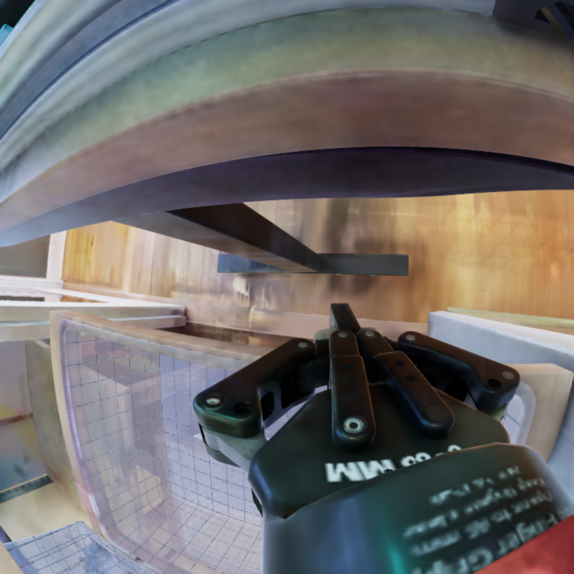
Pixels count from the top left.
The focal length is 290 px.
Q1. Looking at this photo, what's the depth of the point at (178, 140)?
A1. 2.6in

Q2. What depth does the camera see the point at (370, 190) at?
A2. 4.1in

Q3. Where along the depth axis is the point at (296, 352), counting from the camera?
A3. 4.5in

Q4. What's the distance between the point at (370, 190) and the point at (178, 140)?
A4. 2.8in

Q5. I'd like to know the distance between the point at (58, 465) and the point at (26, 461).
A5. 15.2in

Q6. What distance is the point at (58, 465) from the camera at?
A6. 23.5in

